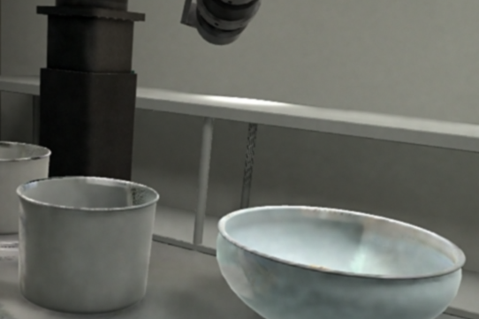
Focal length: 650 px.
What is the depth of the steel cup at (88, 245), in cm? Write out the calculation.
True size ≈ 11.1 cm
Endpoints: (18, 245), (151, 245)
Apparent size = 151 − 18 = 133 px
Distance = focal length × true size ÷ apparent size = 650 × 11.1 ÷ 133 = 54.2 cm
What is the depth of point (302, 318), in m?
0.460
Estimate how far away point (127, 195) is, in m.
0.608
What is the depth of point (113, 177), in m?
1.248
